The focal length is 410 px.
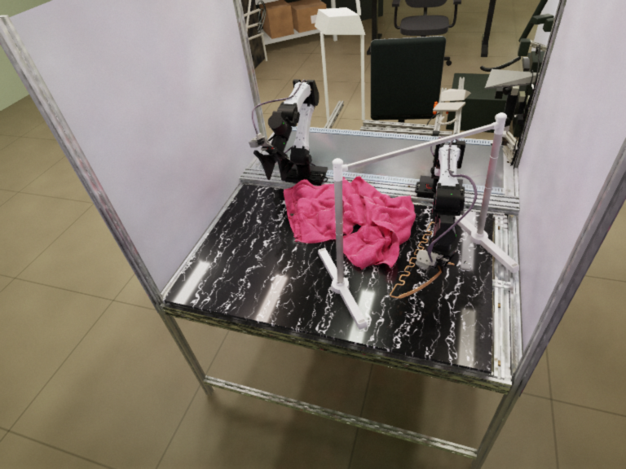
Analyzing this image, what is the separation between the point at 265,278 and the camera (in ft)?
4.98

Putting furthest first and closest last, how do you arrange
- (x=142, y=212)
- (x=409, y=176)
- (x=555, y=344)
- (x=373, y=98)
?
(x=373, y=98) > (x=555, y=344) > (x=409, y=176) > (x=142, y=212)

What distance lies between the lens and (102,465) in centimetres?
182.3

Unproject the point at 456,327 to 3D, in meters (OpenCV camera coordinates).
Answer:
(0.449, 0.291, 1.291)

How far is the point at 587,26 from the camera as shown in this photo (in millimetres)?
1098

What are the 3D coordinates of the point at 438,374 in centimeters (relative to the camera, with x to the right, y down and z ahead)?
(38.2, 42.5, 125.7)

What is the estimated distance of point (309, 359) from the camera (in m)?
2.10

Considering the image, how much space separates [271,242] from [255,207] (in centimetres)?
24.7

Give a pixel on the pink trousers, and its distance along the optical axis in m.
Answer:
(386, 217), 1.611 m

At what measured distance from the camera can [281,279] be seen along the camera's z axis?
1.50 metres

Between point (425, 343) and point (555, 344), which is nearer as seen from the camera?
point (425, 343)

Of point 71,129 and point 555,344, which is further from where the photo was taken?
point 555,344

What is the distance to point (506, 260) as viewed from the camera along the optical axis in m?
1.44

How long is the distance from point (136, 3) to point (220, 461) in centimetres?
176.6

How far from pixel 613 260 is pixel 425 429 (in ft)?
5.03

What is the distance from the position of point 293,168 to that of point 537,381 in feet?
4.95

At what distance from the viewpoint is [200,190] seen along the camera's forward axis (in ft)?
5.62

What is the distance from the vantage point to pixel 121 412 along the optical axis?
199.3cm
